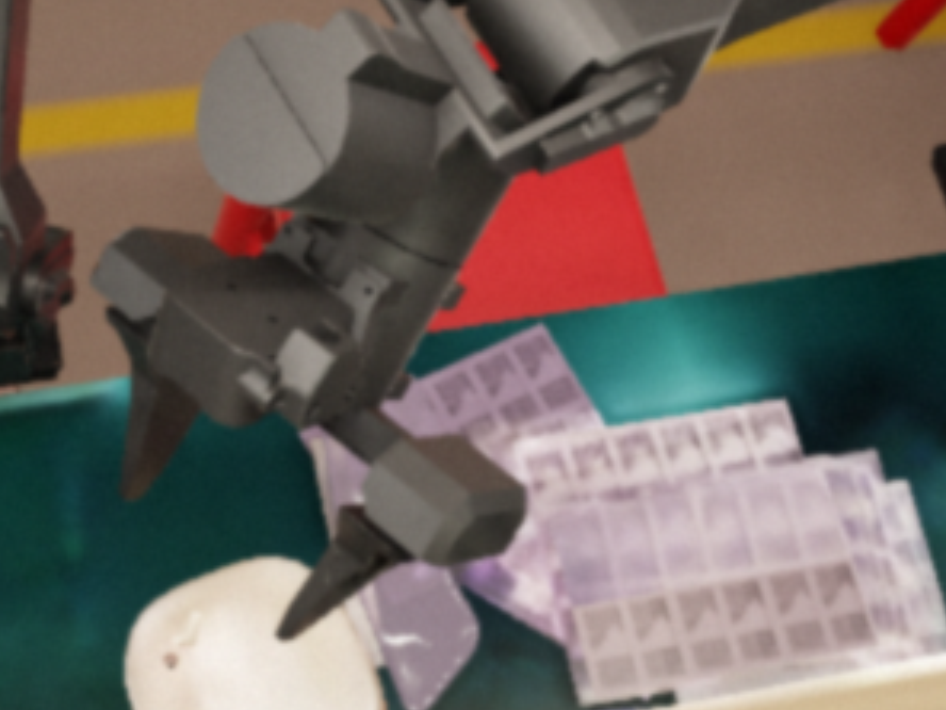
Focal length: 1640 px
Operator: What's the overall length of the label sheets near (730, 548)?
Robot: 0.164 m
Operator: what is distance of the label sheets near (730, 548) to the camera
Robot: 0.919 m
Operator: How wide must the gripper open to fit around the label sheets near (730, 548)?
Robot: 0.104 m
